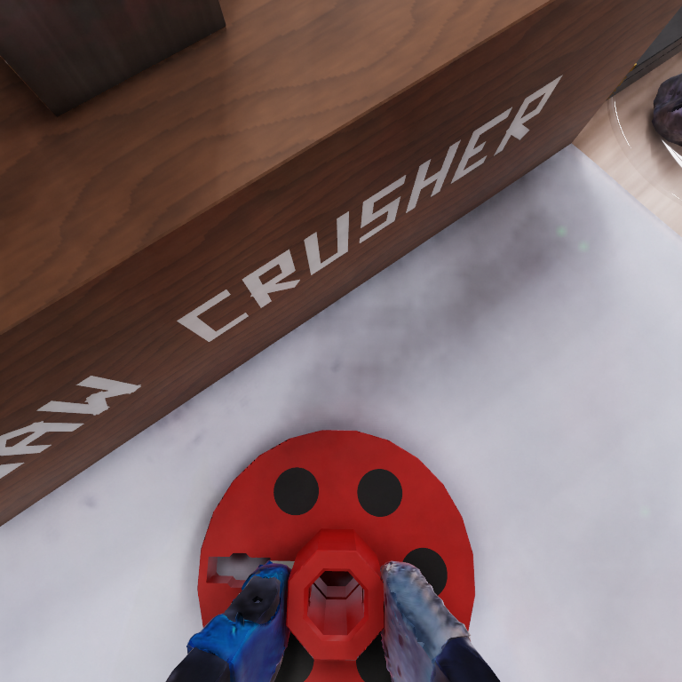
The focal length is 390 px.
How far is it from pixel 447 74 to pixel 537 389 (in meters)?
0.099

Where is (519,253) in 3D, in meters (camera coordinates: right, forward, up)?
(0.063, 0.137, 0.031)

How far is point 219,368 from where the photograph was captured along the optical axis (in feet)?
0.386

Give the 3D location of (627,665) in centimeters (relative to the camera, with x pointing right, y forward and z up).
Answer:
(8.1, 11.0, -9.2)

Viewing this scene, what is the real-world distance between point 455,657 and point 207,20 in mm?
113

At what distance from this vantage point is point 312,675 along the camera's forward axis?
0.101m

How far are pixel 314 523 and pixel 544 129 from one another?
13.2 cm

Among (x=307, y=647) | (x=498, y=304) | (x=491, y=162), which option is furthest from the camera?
(x=498, y=304)

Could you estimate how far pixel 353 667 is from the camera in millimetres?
101

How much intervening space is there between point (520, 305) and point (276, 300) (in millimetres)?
86

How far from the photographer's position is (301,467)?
11.2cm

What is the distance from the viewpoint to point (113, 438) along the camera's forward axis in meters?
0.112

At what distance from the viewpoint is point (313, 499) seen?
0.363 ft

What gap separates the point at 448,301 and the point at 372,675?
11.0 centimetres

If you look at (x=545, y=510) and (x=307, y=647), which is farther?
(x=545, y=510)

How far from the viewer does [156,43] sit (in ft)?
0.190

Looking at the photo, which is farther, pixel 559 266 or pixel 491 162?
pixel 559 266

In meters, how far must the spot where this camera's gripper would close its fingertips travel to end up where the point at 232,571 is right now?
0.035

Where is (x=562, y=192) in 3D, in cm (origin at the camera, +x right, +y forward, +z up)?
(8.1, 14.1, 5.4)

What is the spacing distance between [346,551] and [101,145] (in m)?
0.092

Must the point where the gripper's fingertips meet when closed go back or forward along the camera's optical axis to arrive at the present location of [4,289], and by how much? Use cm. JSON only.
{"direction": "back", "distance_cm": 5.2}

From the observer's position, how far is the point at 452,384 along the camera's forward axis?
0.127 metres

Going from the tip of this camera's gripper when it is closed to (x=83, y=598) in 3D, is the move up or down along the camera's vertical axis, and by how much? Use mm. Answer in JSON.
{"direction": "down", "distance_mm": 20}

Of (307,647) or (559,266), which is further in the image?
(559,266)

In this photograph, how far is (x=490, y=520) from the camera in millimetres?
118

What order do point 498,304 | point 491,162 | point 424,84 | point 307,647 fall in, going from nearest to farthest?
point 424,84 → point 307,647 → point 491,162 → point 498,304

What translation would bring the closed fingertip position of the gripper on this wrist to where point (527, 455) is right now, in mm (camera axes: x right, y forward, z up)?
(60, 18, 20)
